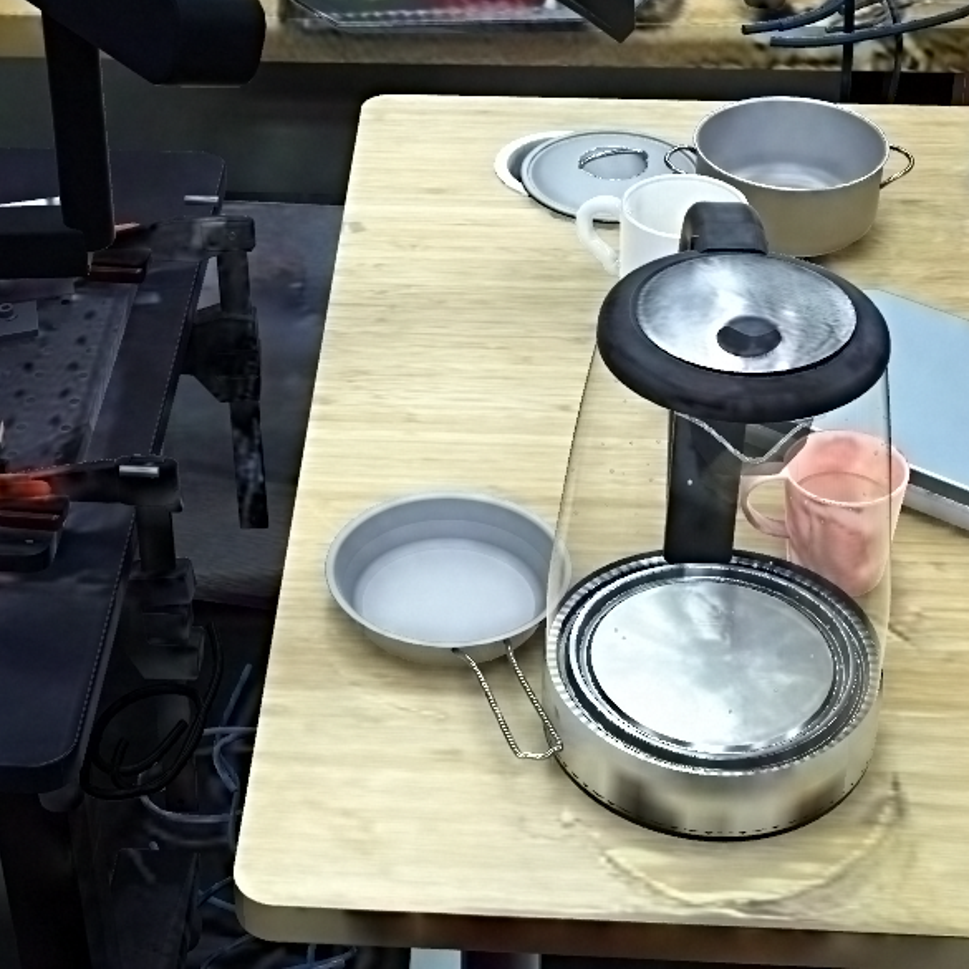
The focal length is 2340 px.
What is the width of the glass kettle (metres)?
~0.14 m

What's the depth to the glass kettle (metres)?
~0.95 m

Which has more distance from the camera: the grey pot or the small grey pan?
the grey pot

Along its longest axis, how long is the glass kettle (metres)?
~0.28 m

